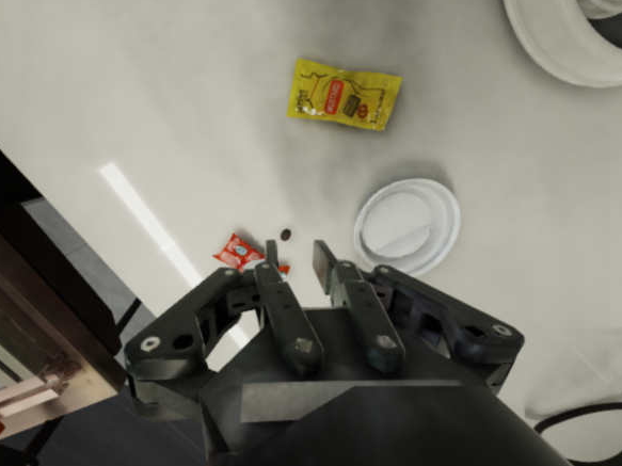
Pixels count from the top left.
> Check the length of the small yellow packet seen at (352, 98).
3.0 inches.
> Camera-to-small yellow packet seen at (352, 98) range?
7.0 inches.
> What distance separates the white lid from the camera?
8.6 inches.
